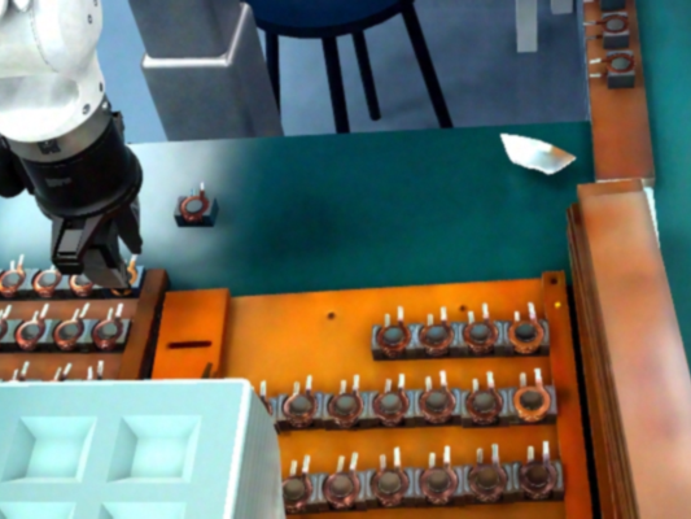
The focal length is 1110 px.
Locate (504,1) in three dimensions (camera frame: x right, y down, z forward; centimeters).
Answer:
(32.5, -52.4, 227.7)

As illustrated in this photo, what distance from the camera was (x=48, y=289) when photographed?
2.975ft

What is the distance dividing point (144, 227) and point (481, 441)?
367mm

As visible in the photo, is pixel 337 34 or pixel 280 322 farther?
pixel 337 34

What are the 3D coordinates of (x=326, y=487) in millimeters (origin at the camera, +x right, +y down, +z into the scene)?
(-13, 154, 753)

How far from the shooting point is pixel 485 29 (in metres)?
2.231

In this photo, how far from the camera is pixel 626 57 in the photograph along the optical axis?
3.213ft

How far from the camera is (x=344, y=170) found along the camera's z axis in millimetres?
979

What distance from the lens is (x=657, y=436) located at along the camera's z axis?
676 mm

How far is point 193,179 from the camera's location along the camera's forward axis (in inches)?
39.32

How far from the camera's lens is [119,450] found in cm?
49.6

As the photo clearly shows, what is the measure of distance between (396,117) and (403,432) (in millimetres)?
1376

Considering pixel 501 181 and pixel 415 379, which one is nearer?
pixel 415 379

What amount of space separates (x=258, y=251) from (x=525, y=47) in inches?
53.45

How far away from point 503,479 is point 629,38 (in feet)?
1.544

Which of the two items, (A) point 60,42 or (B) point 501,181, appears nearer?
(A) point 60,42

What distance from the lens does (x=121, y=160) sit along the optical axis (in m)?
0.787
